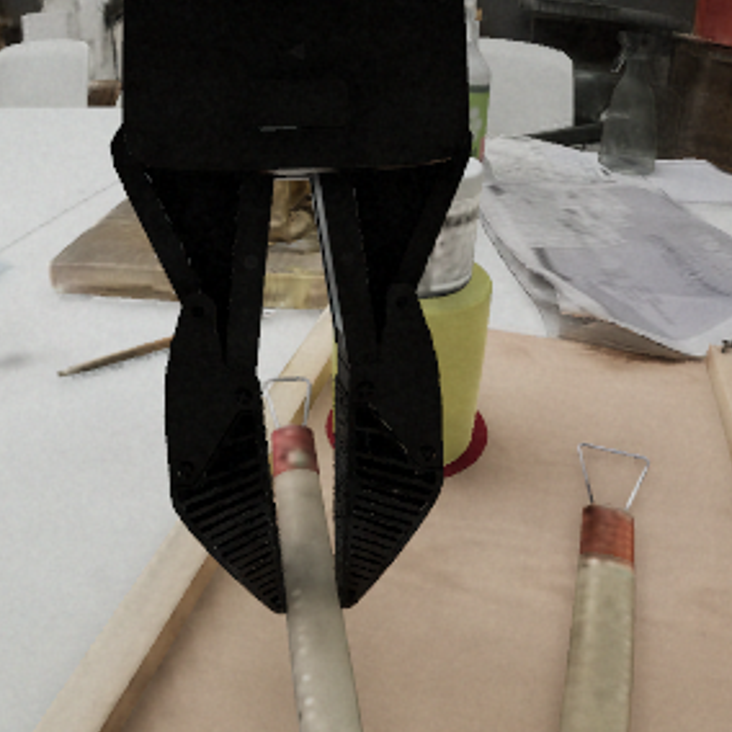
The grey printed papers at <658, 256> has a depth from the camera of 585 mm.
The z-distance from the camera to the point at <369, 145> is 145 mm.
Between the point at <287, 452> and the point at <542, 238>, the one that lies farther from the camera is the point at <542, 238>.
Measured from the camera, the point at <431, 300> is 307 mm away.
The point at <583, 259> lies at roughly 590 mm from the camera.
